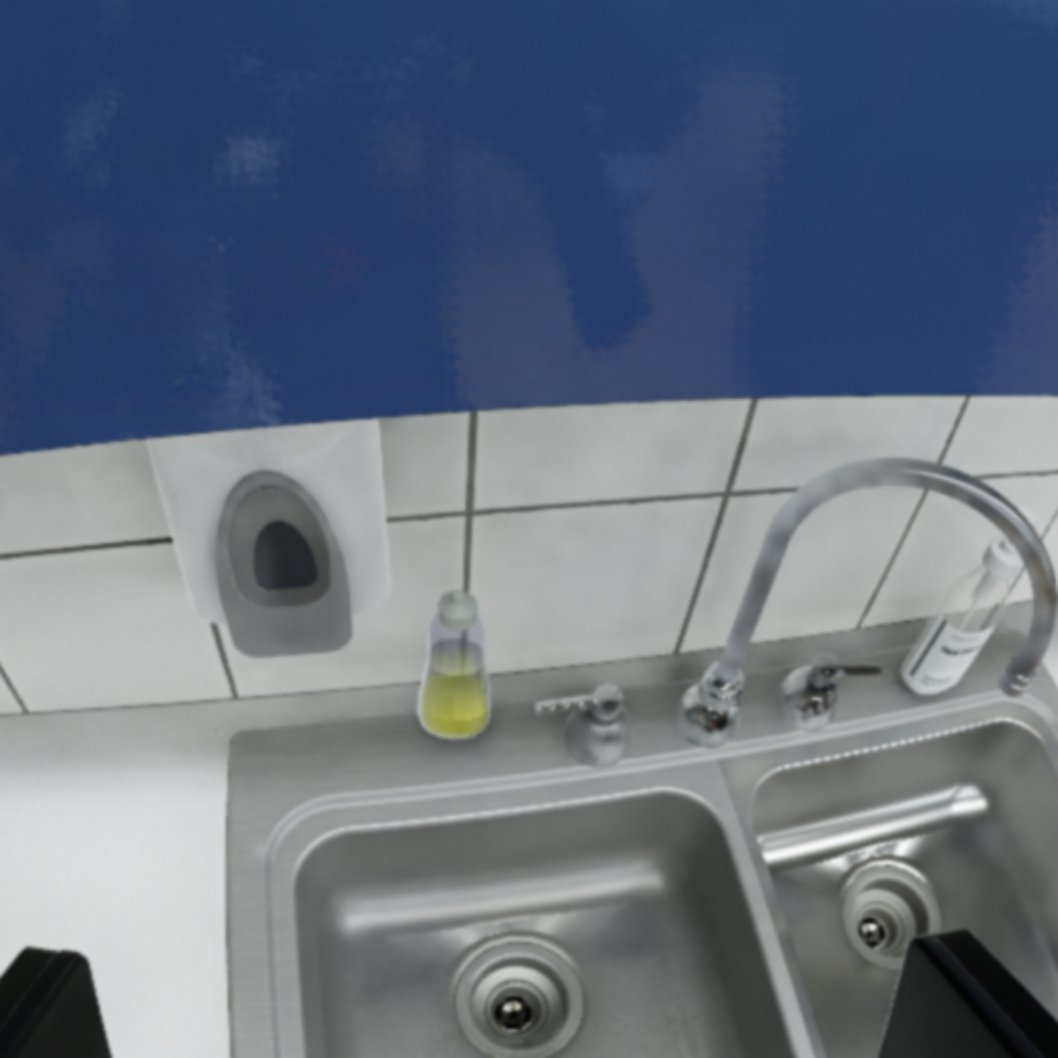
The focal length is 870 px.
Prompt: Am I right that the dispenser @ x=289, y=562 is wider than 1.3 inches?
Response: yes

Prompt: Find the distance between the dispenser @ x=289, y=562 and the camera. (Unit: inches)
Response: 18.8 inches

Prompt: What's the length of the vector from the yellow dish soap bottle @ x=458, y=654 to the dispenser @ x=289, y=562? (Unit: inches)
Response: 8.0 inches

